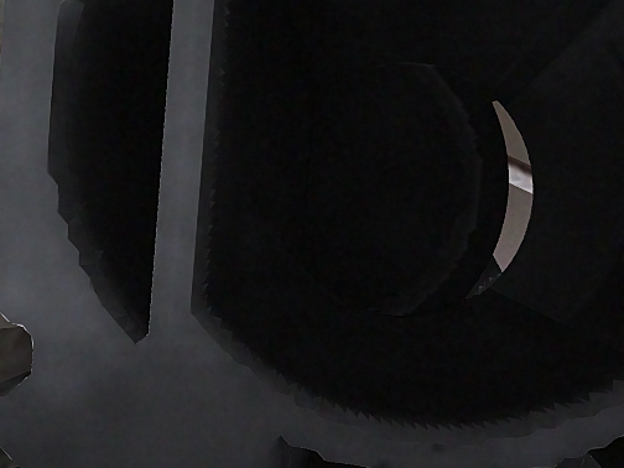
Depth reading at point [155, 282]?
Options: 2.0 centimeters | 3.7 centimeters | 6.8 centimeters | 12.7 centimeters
3.7 centimeters
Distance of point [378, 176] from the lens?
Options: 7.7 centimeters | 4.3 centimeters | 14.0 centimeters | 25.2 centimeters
7.7 centimeters
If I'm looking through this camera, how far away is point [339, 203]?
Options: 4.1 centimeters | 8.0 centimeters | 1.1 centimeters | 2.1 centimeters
8.0 centimeters
